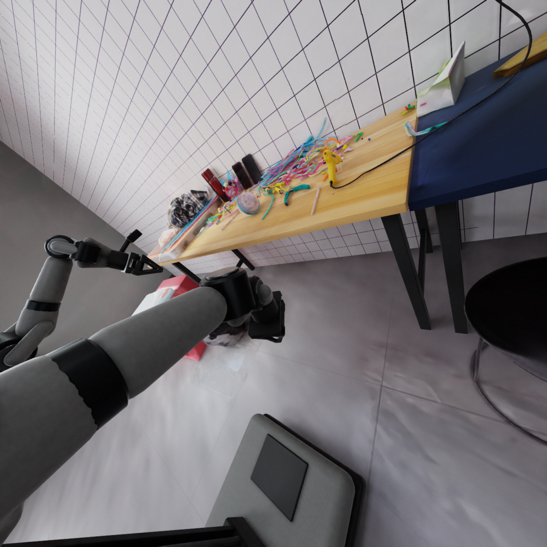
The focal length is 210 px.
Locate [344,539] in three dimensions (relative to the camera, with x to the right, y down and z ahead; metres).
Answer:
(0.201, 0.752, 0.582)

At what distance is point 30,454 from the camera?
0.346ft

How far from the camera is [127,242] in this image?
2.150ft

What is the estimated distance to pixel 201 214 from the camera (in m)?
1.41

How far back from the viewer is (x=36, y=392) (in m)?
0.11

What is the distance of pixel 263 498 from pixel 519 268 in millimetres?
1025

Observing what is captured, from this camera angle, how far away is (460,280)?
64.4 cm

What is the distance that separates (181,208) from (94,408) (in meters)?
1.48

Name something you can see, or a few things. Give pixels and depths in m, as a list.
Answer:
- striped plastic ball (245,203): 0.910 m
- crumpled plaid shirt (192,200): 1.428 m
- white carton (451,82): 0.567 m
- black stool (513,316): 0.441 m

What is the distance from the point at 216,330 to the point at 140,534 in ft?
3.25

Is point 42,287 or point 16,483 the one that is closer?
point 16,483

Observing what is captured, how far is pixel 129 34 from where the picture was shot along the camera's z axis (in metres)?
0.96

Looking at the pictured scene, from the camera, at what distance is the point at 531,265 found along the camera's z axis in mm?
480

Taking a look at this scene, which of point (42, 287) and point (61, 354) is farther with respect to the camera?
point (42, 287)

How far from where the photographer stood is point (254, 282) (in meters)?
0.32

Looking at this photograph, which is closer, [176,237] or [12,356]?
[12,356]

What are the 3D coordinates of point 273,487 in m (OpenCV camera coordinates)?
(-0.001, 0.738, 0.709)

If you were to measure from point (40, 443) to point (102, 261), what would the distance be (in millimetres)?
635
